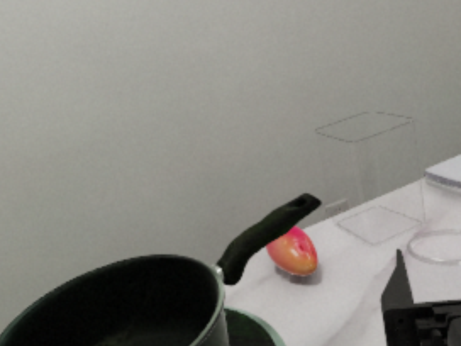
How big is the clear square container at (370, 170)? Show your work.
Real span ≈ 21.4 cm
Edges: (361, 113), (388, 242)
Apparent span = √((388 − 361)² + (242 − 113)²) = 132 px
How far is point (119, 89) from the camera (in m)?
1.363
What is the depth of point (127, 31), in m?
1.349
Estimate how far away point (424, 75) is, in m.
1.748
